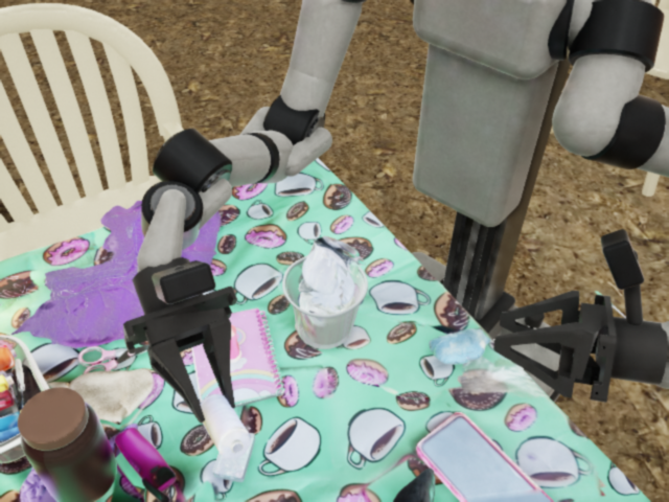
From where the picture was taken, the clear round plastic tub at pixel [317, 333] is about 0.86 meters away.
From where the picture was taken, the white thread spool at pixel [218, 416] is about 0.56 meters away.
From where the picture was taken, the dark brown jar at pixel [81, 464] is about 0.67 meters away.
From where the picture was taken, point [233, 183] is about 0.73 meters away.
From where the picture was taken, point [116, 276] is about 0.98 meters away.
